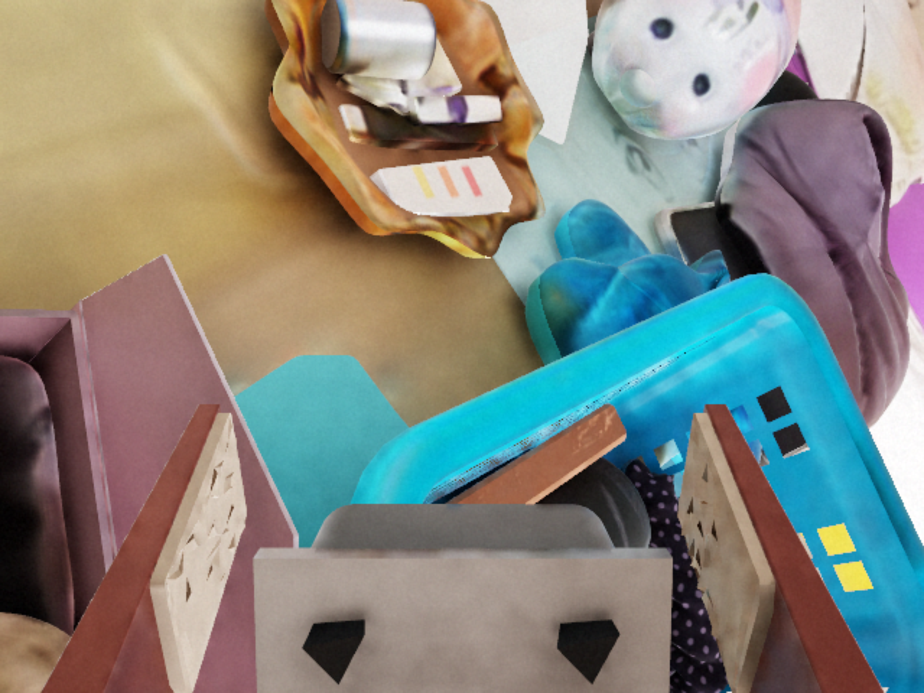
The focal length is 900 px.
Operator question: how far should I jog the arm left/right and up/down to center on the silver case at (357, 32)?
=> left 4.3 centimeters, up 1.8 centimeters
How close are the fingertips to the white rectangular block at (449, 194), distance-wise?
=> 25.7 centimeters
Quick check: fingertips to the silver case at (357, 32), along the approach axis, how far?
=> 25.8 centimeters
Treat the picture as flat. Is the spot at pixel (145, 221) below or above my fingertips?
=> above
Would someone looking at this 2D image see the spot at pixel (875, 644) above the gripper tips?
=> no
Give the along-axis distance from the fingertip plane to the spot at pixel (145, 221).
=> 17.4 centimeters
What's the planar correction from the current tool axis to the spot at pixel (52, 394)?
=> left 10.8 centimeters, down 3.6 centimeters
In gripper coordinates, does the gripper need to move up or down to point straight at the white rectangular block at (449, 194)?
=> down
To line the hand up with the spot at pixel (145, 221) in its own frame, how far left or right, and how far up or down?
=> left 11.2 centimeters, down 2.9 centimeters
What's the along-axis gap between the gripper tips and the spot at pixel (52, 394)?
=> 7.5 centimeters
